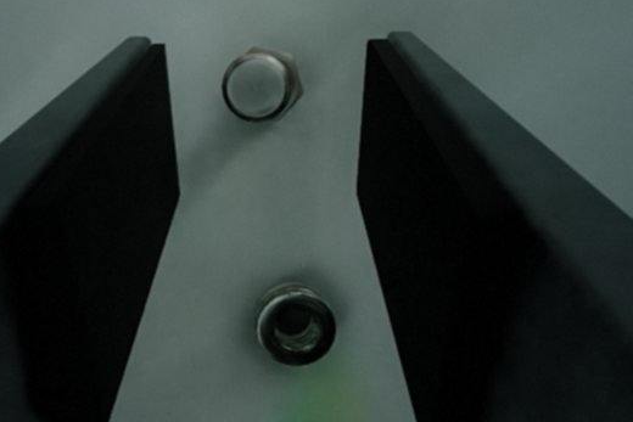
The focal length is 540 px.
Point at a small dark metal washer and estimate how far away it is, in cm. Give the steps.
Location: (309, 300)
Endpoints: (257, 327), (335, 327)
Size in pixels = 335 - 257 = 78 px
True size ~ 1.9 cm
Depth = focal length * true size / size in pixels = 540 * 1.9 / 78 = 13.2 cm
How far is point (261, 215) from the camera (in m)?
0.138
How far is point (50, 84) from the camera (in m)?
0.136
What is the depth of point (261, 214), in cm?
13.8
